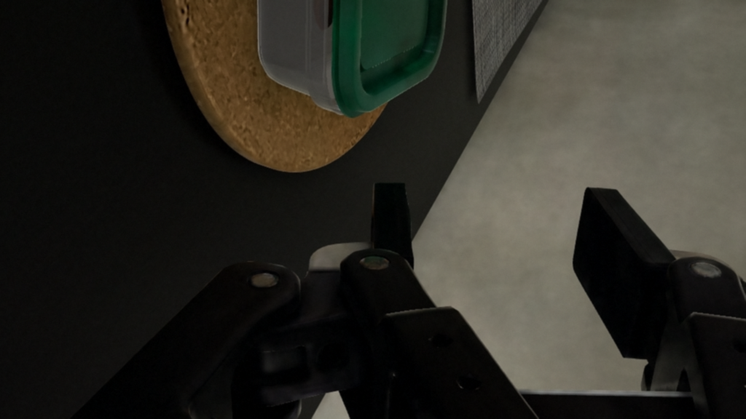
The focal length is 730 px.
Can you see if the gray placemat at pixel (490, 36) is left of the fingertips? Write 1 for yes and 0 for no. 0
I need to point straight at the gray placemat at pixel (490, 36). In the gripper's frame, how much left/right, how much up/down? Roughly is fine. 6 cm to the right, 2 cm down
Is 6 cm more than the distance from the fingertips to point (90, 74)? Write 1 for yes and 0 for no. 0
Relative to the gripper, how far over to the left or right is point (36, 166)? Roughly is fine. 11 cm to the left
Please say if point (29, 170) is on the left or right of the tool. Left
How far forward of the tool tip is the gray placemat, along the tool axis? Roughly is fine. 33 cm
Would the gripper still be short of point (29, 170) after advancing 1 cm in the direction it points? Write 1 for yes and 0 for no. 1
